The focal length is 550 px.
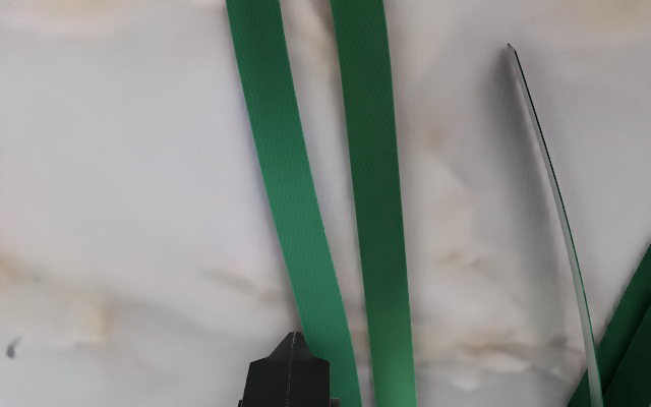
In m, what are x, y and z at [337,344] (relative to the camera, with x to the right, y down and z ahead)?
(0.004, 0.050, 0.196)

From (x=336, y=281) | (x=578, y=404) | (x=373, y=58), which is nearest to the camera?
(x=373, y=58)

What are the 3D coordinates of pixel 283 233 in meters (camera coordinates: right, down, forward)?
(-0.014, 0.010, 0.185)

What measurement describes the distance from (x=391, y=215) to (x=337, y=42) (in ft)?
0.189

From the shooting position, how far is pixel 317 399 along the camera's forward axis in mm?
152

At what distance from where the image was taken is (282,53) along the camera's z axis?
6.60 inches

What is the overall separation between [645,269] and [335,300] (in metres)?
0.109

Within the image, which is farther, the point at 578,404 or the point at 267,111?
the point at 578,404

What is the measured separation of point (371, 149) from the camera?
0.174 meters

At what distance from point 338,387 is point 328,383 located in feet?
0.146

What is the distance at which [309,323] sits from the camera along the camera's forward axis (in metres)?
0.194

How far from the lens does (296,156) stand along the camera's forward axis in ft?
0.581

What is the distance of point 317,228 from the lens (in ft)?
0.602

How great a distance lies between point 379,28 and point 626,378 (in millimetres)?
155

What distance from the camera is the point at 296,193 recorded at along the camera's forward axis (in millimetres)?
181

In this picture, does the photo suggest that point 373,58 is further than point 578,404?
No

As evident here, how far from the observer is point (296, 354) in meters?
0.178
